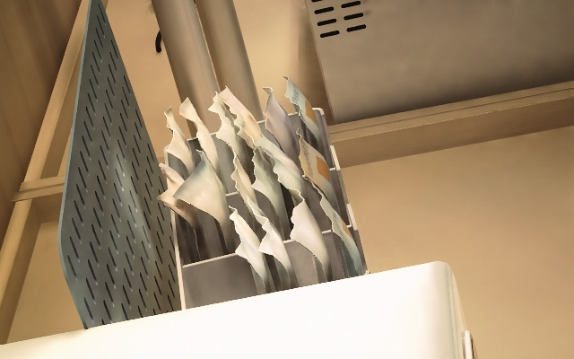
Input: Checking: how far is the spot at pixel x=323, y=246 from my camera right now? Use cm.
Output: roughly 91.2 cm
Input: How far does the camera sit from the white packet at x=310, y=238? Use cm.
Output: roughly 90.7 cm
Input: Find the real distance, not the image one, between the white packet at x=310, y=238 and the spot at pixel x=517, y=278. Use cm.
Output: roughly 56.4 cm
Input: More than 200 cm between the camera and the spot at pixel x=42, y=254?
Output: no
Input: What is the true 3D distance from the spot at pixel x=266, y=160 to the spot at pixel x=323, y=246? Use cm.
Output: roughly 12.3 cm
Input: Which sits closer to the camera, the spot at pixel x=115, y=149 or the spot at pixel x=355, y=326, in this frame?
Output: the spot at pixel x=355, y=326
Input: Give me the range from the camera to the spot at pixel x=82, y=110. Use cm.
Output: roughly 96.5 cm
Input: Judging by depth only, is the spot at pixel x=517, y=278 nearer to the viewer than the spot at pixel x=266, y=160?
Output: no
